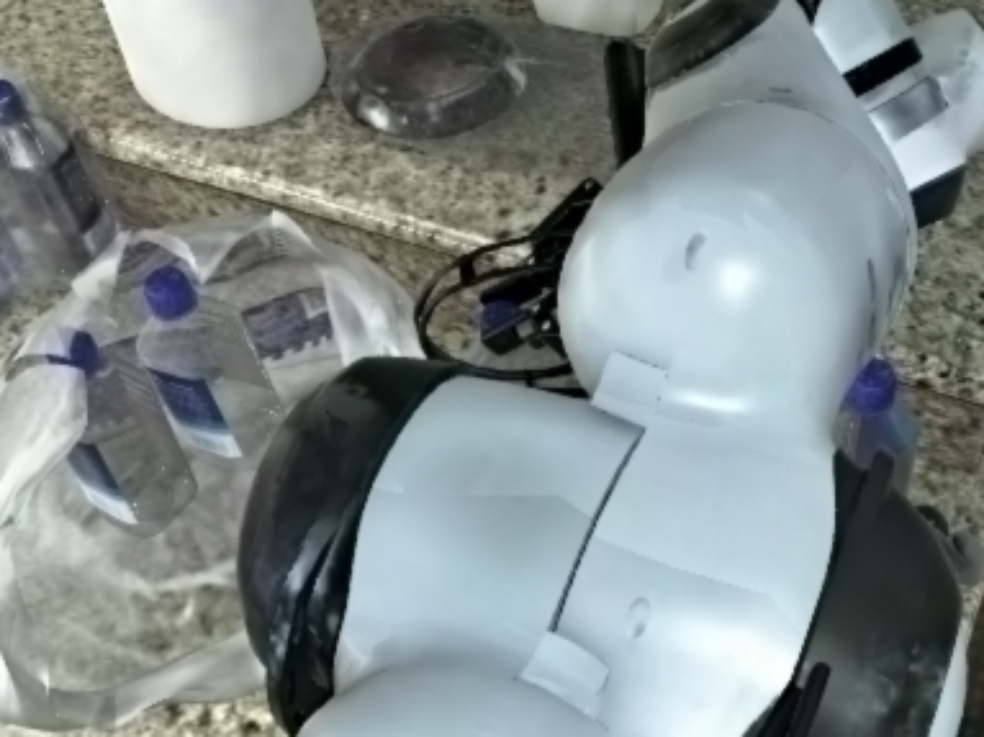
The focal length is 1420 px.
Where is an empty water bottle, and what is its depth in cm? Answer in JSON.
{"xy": [232, 414], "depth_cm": 100.2}
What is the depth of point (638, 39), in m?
1.21
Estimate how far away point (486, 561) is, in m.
0.38
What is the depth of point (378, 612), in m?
0.37
